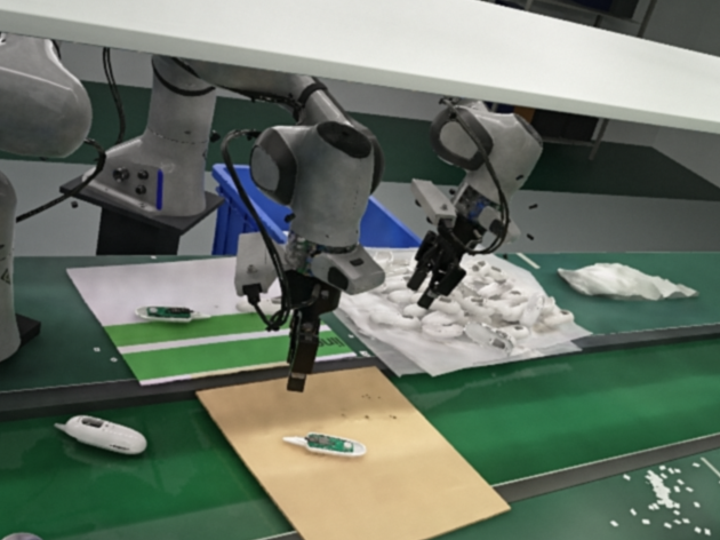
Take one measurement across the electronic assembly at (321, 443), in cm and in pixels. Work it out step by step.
True size ~ 11.3 cm
Edges: (283, 437), (365, 450)
Size in the image = sqrt((365 - 283)**2 + (450 - 437)**2) = 83 px
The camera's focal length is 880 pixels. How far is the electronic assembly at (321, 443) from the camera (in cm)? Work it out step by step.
Distance = focal length * true size / size in the image = 880 * 11.3 / 83 = 119.8 cm
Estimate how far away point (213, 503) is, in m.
1.078
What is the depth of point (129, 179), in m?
1.620
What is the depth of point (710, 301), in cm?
220.4
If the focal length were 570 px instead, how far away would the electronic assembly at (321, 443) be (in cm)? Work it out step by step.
Distance = focal length * true size / size in the image = 570 * 11.3 / 83 = 77.6 cm
